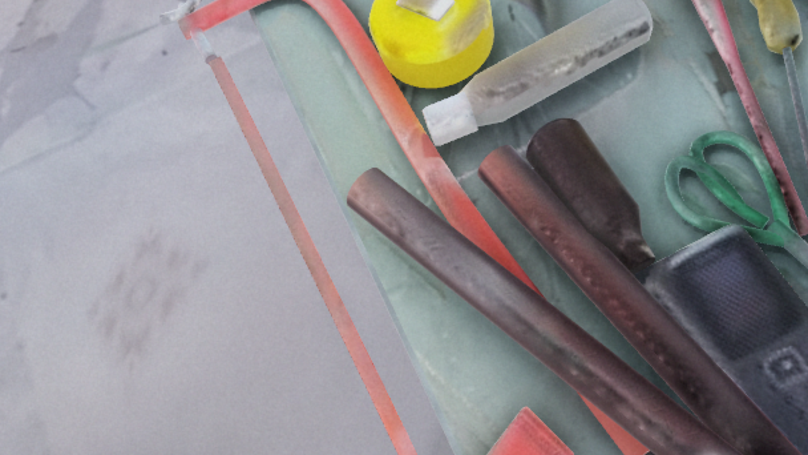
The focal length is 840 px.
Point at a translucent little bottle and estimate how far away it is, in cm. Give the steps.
Location: (514, 77)
Endpoints: (471, 107), (648, 10)
Apparent span = √((648 - 471)² + (107 - 10)²) = 202 px
Actual span ≈ 10.6 cm
Depth = focal length × actual span / apparent span = 840 × 10.6 / 202 = 44.1 cm
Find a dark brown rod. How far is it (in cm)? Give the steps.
Location: (509, 293)
Endpoints: (546, 366), (578, 326)
Apparent span = √((578 - 546)² + (366 - 326)²) = 51 px
Actual span ≈ 2.3 cm
Depth = focal length × actual span / apparent span = 840 × 2.3 / 51 = 37.9 cm
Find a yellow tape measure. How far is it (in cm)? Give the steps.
Location: (439, 15)
Endpoints: (377, 49), (490, 3)
Apparent span = √((490 - 377)² + (49 - 3)²) = 122 px
Actual span ≈ 6.6 cm
Depth = focal length × actual span / apparent span = 840 × 6.6 / 122 = 45.4 cm
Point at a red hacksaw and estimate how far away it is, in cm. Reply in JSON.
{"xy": [328, 5], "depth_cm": 49.8}
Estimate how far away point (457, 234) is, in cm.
39.7
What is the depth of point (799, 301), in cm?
38.9
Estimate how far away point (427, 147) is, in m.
0.455
